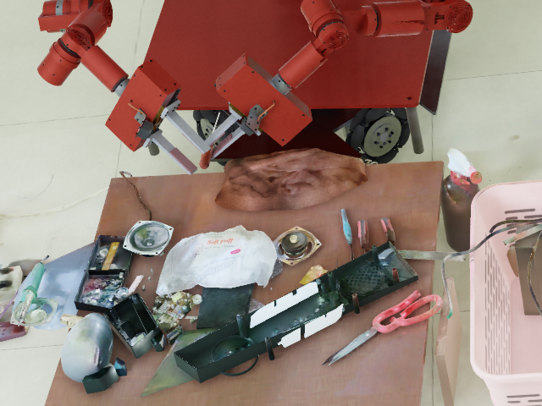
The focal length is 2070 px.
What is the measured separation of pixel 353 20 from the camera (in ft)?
11.751

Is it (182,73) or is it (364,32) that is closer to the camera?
(364,32)

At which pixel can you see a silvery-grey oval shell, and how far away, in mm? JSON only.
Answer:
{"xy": [81, 347], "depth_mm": 3587}

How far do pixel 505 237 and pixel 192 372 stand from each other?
2.087 feet

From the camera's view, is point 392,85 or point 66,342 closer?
point 66,342

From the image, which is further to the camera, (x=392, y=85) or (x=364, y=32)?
(x=392, y=85)

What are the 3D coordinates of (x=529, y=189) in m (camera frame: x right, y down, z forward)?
(0.459, -0.025, 3.679)

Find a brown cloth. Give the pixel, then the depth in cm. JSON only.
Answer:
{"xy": [298, 178], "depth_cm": 387.3}

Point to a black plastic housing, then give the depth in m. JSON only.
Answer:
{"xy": [375, 266], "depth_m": 3.674}

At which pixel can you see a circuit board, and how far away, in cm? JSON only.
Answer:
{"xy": [174, 307], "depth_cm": 371.1}

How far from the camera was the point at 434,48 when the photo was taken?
413.4 cm

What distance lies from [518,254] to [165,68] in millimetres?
823

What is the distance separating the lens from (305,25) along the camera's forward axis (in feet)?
13.268

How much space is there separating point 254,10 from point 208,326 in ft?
2.460

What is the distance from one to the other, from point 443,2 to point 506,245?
0.461 meters

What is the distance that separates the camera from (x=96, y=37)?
3.782 metres

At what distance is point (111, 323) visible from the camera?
12.045ft

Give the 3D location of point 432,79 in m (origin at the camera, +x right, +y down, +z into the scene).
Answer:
(0.317, -0.243, 4.069)

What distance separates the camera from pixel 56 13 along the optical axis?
3.914 metres

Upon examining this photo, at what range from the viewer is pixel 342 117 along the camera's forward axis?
13.245 feet

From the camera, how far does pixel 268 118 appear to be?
360.0 cm
